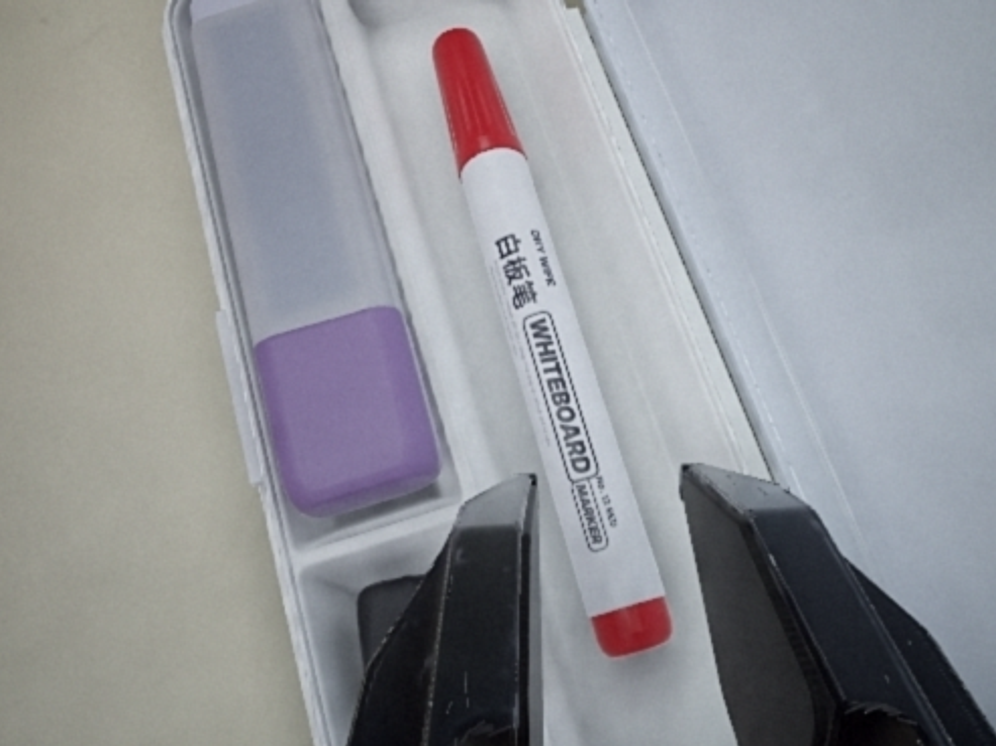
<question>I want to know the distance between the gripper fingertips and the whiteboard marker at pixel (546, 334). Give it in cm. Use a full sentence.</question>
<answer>From the fingertips, the distance to the whiteboard marker at pixel (546, 334) comes to 4.1 cm.</answer>
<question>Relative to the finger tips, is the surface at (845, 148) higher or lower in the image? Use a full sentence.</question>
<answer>The surface at (845, 148) is higher in the image.</answer>
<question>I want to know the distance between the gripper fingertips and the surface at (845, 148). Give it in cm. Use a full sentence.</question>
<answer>From the fingertips, the distance to the surface at (845, 148) comes to 7.4 cm.</answer>
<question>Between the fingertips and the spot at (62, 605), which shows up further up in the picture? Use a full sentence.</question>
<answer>In the picture, the fingertips appear further up.</answer>
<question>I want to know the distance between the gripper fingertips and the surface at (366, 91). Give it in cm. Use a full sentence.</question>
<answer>From the fingertips, the distance to the surface at (366, 91) comes to 10.6 cm.</answer>
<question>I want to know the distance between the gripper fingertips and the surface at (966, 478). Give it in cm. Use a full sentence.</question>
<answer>From the fingertips, the distance to the surface at (966, 478) comes to 5.9 cm.</answer>
